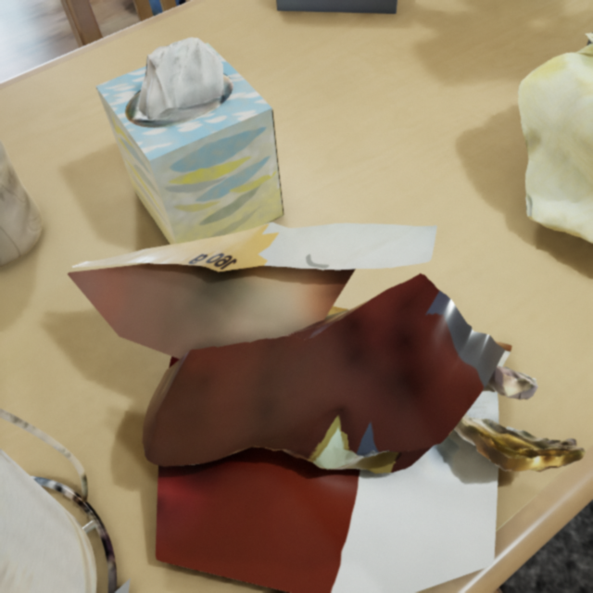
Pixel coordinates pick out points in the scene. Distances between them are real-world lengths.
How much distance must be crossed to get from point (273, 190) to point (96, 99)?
11.53 inches

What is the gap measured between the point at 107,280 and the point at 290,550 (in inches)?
8.92

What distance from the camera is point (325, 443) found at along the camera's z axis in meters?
0.40

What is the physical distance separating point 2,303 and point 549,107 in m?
0.51

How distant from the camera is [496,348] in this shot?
1.269 ft

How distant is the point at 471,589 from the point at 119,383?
30.5 cm

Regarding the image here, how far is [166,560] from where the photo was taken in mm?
426

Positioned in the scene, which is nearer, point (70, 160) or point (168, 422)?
point (168, 422)

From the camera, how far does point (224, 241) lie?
1.459ft

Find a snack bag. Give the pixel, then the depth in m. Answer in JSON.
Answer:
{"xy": [367, 368], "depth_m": 0.387}

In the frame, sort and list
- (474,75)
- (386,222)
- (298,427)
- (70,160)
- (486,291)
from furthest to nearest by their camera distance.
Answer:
1. (474,75)
2. (70,160)
3. (386,222)
4. (486,291)
5. (298,427)

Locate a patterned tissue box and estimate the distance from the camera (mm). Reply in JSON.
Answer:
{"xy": [195, 126], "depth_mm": 509}

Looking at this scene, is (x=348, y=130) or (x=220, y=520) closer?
(x=220, y=520)

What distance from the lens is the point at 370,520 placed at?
42.3cm

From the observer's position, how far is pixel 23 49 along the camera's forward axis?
217.4cm

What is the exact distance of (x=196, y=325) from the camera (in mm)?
432

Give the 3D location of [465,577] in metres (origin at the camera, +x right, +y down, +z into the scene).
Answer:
(0.112, 0.187, 0.426)

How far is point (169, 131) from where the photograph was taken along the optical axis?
1.665 feet

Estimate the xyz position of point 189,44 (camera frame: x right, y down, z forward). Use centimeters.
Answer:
(-8.4, -19.8, 50.4)
